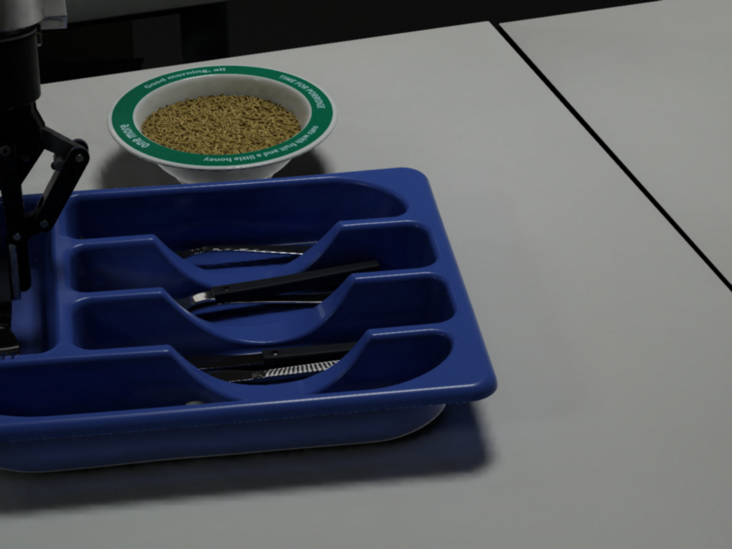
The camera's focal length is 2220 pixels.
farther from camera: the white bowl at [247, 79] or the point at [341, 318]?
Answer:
white bowl at [247, 79]
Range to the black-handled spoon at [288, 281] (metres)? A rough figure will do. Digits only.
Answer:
1.5
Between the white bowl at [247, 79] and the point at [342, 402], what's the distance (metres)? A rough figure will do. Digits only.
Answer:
0.4
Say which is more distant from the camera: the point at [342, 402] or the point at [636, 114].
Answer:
point at [636, 114]
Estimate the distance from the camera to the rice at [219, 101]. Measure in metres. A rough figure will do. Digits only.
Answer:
1.7
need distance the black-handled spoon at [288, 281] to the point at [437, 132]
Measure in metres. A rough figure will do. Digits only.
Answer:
0.3
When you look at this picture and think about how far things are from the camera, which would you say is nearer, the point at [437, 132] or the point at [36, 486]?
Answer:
point at [36, 486]
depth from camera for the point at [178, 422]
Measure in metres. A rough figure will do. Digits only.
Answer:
1.3
